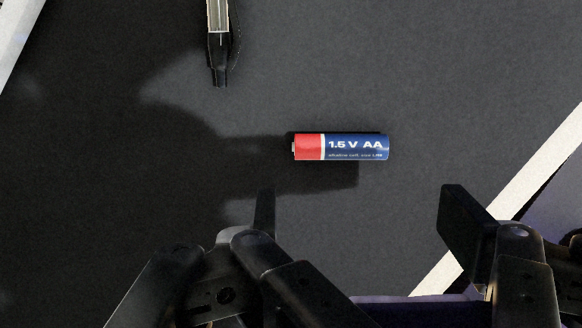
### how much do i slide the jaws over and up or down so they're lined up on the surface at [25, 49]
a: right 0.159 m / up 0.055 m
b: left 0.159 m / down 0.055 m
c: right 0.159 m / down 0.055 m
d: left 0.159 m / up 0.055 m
d

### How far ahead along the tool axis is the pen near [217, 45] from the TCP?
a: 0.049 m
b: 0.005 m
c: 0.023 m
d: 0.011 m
a

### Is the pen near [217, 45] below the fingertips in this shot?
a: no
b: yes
a

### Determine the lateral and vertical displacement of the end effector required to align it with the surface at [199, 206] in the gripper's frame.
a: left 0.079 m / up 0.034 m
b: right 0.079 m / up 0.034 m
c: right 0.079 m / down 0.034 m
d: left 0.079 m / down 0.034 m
d

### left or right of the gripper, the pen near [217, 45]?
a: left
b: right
a

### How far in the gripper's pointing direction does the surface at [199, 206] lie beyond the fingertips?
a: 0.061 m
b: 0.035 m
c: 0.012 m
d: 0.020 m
a

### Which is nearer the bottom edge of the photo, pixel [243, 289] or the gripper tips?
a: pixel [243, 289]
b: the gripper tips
a

